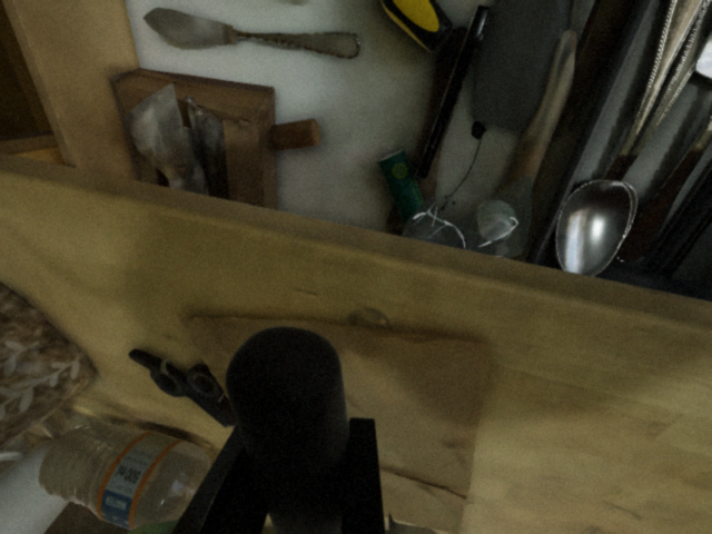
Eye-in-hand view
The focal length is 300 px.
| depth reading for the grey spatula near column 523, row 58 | 23.1 cm |
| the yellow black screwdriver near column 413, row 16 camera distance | 21.7 cm |
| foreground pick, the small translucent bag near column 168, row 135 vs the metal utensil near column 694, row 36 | The metal utensil |
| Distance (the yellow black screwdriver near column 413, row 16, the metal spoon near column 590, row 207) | 20.8 cm |
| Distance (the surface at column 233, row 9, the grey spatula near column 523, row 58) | 24.7 cm |
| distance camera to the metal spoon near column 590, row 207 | 25.9 cm |
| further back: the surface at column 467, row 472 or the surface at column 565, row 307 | The surface at column 467, row 472 |
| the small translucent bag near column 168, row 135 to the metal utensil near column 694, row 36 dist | 39.5 cm |
